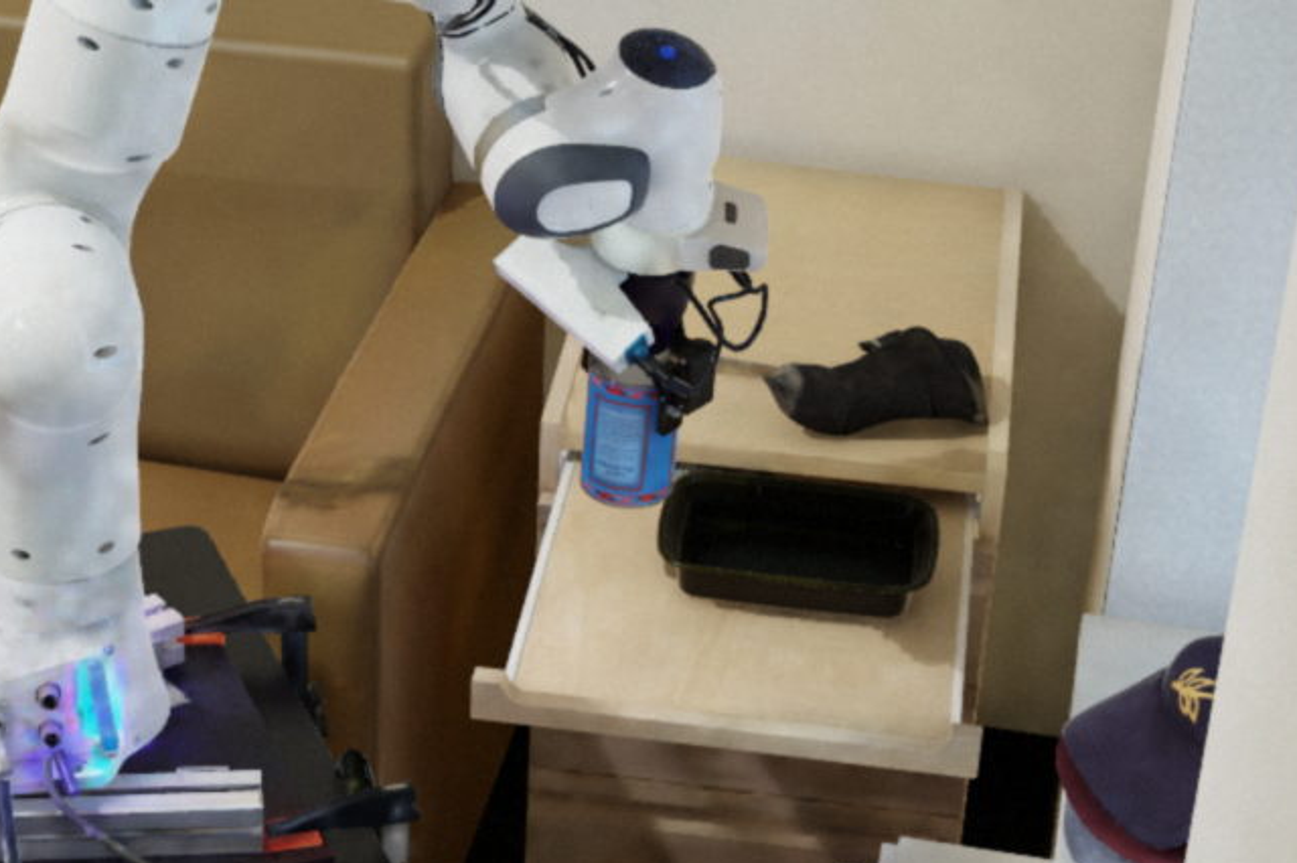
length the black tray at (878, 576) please approximately 22 centimeters
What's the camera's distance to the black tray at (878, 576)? approximately 259 centimeters
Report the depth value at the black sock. approximately 270 centimeters
